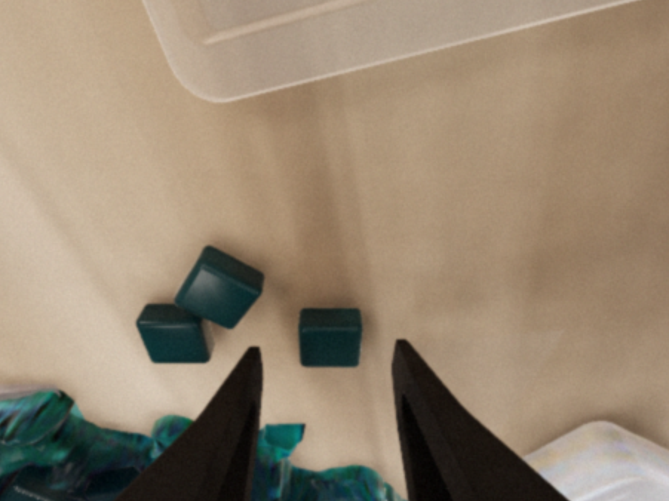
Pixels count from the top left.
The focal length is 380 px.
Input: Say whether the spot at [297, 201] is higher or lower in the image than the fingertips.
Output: higher
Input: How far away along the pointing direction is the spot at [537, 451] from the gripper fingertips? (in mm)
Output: 10 millimeters
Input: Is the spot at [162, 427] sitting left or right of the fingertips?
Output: left
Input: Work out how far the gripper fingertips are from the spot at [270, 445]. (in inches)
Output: 2.9 inches
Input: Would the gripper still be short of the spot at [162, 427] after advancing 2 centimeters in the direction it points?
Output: nope
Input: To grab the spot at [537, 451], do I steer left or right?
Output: right
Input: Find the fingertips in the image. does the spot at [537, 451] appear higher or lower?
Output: lower
